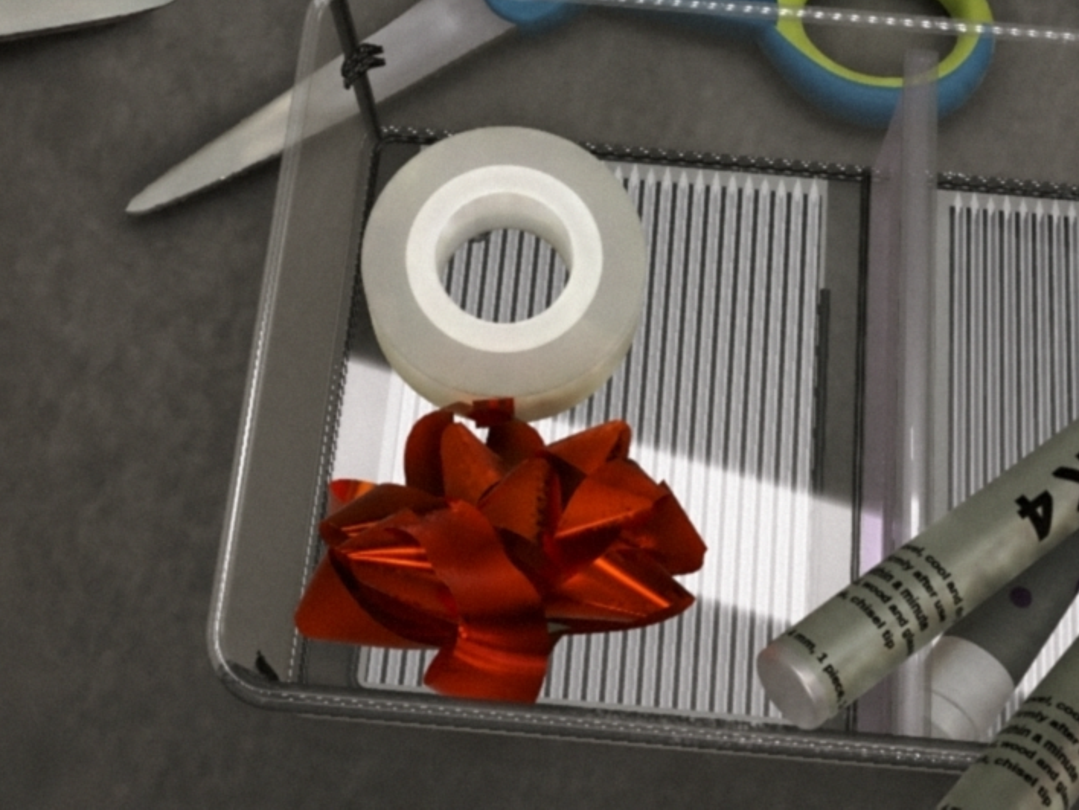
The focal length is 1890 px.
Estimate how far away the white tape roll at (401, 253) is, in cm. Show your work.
True size ≈ 5.6 cm
Edge pixels: (480, 409), (525, 128)
Size in the image = √((525 − 480)² + (409 − 128)²) = 285 px
Depth = focal length × true size ÷ size in the image = 1890 × 5.6 ÷ 285 = 37.1 cm
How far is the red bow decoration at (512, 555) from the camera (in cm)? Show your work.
True size ≈ 6.1 cm
Edge pixels: (320, 533), (679, 575)
Size in the image = √((679 − 320)² + (575 − 533)²) = 361 px
Depth = focal length × true size ÷ size in the image = 1890 × 6.1 ÷ 361 = 31.9 cm
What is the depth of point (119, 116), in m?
0.382
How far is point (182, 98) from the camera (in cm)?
38.4
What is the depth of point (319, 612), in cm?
32.1
